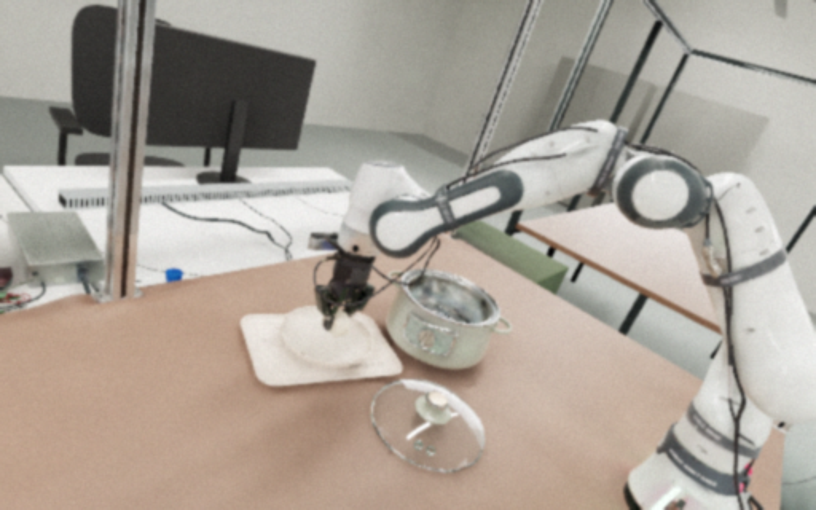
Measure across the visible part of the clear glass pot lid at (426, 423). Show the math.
True size: about 22.3 cm
Opposite edges: (373, 397), (482, 452)
Size in pixels = sqrt((482 - 373)^2 + (452 - 397)^2) = 122 px
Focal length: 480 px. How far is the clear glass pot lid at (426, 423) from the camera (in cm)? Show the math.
Depth = focal length * true size / size in pixels = 480 * 22.3 / 122 = 87.7 cm
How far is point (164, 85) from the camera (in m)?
1.41
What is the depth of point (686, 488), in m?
0.80
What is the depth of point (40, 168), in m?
1.41
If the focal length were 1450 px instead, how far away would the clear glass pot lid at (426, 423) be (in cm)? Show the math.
Depth = focal length * true size / size in pixels = 1450 * 22.3 / 122 = 265.0 cm
